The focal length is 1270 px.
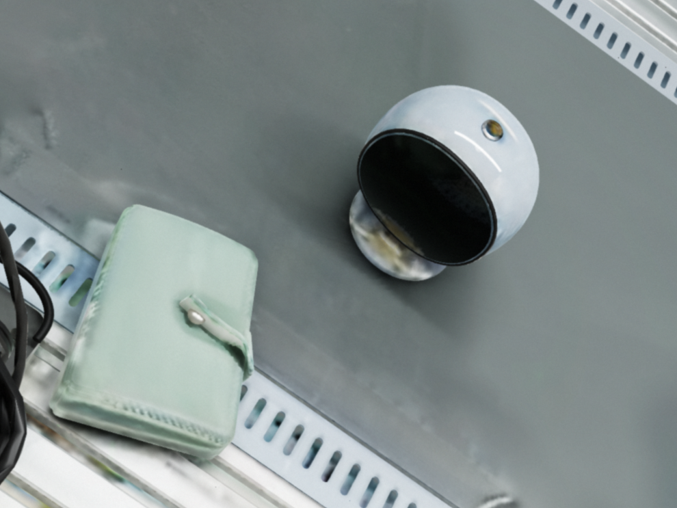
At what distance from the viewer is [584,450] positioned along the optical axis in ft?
2.175

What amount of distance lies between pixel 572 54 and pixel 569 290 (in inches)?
7.07

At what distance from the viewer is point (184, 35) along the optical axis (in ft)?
2.257

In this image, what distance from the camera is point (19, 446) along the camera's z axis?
0.326 m

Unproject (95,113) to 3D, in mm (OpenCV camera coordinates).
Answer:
(-123, -71, 639)

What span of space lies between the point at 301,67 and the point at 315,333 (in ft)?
0.546

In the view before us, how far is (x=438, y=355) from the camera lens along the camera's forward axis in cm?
65.4

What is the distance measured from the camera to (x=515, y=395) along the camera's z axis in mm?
662

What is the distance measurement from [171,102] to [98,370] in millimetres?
182

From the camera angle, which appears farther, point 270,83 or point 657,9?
point 657,9

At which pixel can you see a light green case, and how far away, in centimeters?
(166,310), 56.2 centimeters

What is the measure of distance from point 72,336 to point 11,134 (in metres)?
0.109

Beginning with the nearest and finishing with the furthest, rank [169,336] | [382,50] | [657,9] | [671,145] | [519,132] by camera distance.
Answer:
[169,336]
[519,132]
[382,50]
[671,145]
[657,9]

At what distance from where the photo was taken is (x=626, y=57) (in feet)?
2.736

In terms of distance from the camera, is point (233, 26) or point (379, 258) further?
point (233, 26)

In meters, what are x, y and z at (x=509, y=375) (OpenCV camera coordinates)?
(0.090, 0.064, 0.667)

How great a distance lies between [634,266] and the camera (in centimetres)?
74.4

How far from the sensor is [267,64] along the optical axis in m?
0.702
